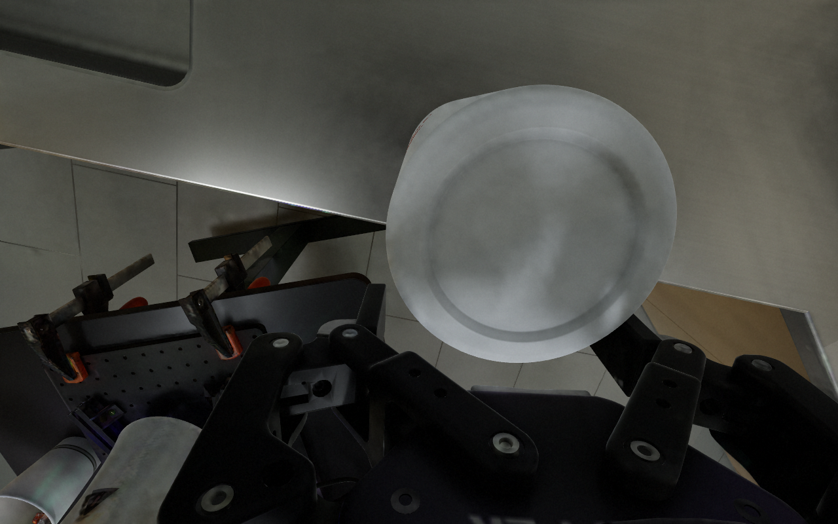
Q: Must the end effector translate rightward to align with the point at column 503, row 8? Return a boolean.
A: True
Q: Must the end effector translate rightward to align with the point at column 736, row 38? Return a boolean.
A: True
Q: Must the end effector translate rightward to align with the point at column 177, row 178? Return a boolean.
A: False
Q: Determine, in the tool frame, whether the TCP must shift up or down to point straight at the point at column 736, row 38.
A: Up.
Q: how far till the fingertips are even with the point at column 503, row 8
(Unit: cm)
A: About 18.7cm.
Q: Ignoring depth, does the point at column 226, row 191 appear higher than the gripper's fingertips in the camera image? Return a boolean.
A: True.
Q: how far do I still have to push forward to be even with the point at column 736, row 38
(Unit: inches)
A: About 7.4in.
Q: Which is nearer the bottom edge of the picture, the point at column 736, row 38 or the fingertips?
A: The fingertips.
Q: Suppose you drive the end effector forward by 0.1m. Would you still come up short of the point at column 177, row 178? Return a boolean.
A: True
